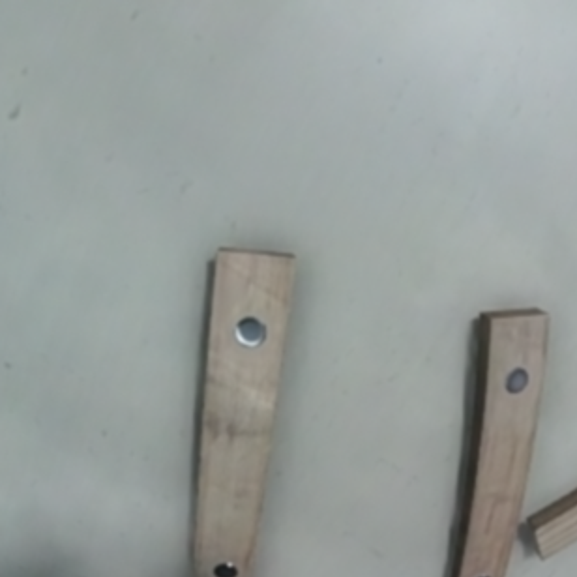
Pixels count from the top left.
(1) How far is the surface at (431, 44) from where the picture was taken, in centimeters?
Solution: approx. 10.6 cm
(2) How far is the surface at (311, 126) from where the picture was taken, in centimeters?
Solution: approx. 10.9 cm
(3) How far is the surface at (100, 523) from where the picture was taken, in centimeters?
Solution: approx. 12.8 cm
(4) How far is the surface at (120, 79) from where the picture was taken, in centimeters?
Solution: approx. 10.4 cm
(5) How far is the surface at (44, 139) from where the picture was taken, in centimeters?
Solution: approx. 10.6 cm
